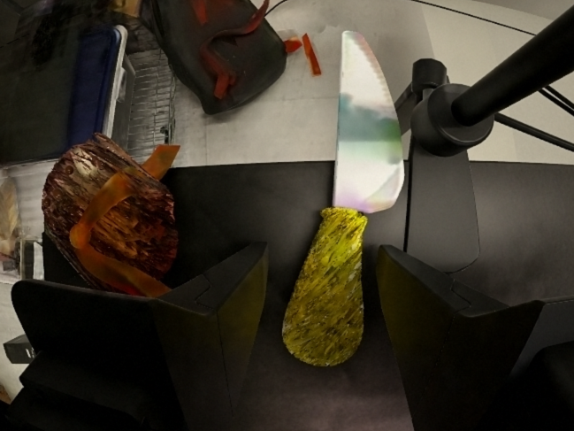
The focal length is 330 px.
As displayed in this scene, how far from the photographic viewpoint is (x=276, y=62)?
82.3cm

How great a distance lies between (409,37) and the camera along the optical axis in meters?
0.888

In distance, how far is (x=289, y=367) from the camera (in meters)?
0.116

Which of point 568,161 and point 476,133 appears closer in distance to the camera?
point 476,133

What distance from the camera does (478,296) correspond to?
0.064 metres

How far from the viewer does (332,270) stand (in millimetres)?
107

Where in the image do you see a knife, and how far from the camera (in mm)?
[320,288], 106 mm

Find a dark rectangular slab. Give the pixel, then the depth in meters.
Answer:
[42,65], 0.565 meters

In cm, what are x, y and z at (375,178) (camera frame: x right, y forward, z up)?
(3.1, 11.4, 1.3)

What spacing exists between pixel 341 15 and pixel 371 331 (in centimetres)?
104.1

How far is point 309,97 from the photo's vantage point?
2.925 feet

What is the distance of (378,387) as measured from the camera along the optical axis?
0.115m

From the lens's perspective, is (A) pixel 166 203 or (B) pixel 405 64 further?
(B) pixel 405 64

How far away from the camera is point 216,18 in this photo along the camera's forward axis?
697 millimetres

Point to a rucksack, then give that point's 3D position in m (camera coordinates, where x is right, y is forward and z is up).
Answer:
(199, 42), at (-0.201, 0.664, 0.396)

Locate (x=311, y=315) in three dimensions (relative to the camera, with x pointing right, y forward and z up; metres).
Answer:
(0.008, 0.105, -0.033)

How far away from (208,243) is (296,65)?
35.45 inches

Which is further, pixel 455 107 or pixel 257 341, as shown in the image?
pixel 257 341

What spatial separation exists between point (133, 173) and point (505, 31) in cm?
131.9

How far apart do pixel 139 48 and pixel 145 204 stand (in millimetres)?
868
